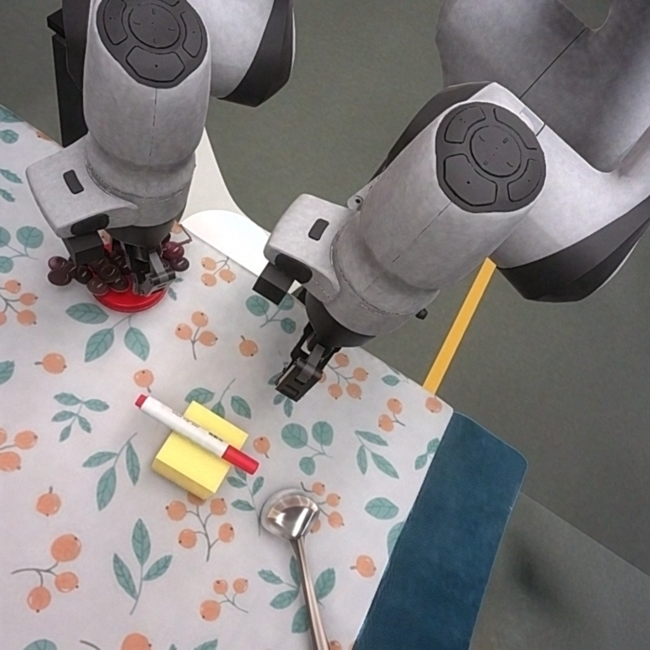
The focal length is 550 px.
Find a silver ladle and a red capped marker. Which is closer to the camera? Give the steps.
Silver ladle: at (287, 504), depth ≈ 61.6 cm
Red capped marker: at (159, 413), depth ≈ 55.3 cm
Comparison: 55.3 < 61.6
Closer: red capped marker
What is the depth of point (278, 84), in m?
0.476
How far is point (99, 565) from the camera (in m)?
0.559
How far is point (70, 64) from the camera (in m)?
0.412
